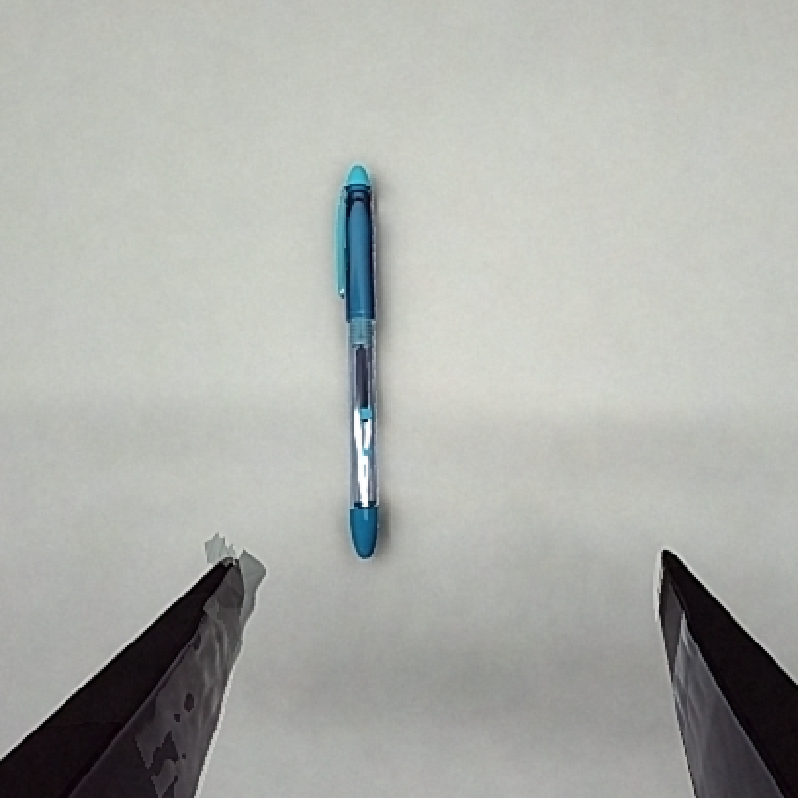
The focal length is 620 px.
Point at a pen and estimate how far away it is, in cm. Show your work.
Location: (360, 339)
Endpoints: (359, 319), (365, 559)
Apparent span = sqrt((365 - 359)**2 + (559 - 319)**2) = 240 px
Real span ~ 8.7 cm
Depth = focal length * real span / apparent span = 620 * 8.7 / 240 = 22.5 cm
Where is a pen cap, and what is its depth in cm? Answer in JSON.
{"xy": [356, 292], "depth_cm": 24.1}
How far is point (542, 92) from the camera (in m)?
0.274
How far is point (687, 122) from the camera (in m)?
0.269
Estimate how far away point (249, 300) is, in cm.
25.5
